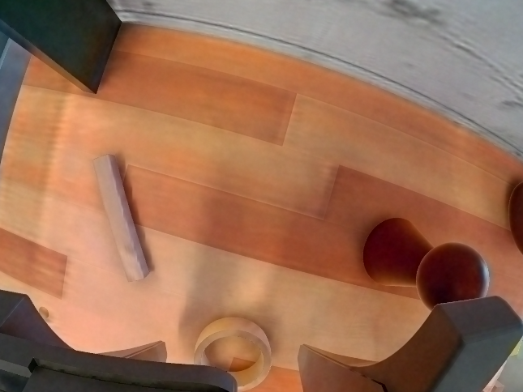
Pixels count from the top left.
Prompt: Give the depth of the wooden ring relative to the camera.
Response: 15.3 cm.

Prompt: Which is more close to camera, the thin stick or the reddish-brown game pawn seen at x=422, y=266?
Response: The reddish-brown game pawn.

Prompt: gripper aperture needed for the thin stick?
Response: 1.2 cm.

